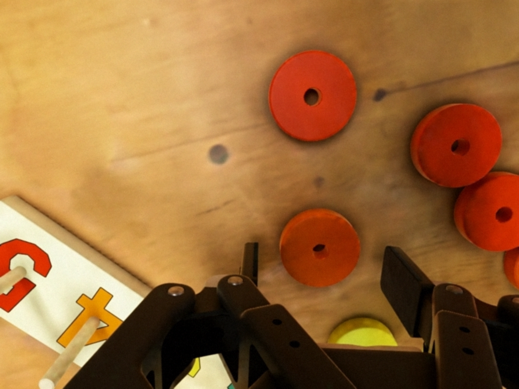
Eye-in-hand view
1. how far left or right do the fingers have to go to be in line with the spot at 286,3
Answer in cm.
1.7 to the left
2. Compute the distance between the fingertips and the spot at 214,48. Answer in cm.
10.6
3. sideways move needed to align with the spot at 320,330 in cm?
0.5 to the right
